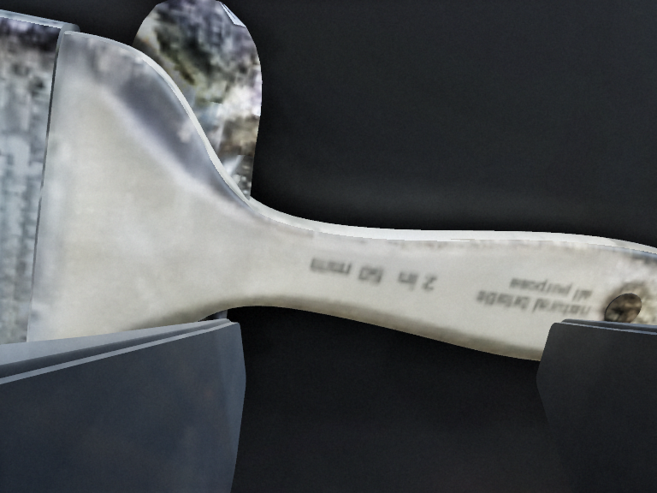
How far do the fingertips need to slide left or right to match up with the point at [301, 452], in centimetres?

Left by 1.4 centimetres.

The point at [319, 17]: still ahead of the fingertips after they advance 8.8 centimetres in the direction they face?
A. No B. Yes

A

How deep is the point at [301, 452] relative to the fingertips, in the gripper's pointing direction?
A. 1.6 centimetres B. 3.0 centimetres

A

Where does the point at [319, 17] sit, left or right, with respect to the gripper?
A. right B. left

B

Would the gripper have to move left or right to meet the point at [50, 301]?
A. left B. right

A

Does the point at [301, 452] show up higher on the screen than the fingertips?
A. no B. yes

A

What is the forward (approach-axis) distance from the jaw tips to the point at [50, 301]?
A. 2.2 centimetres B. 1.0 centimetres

B

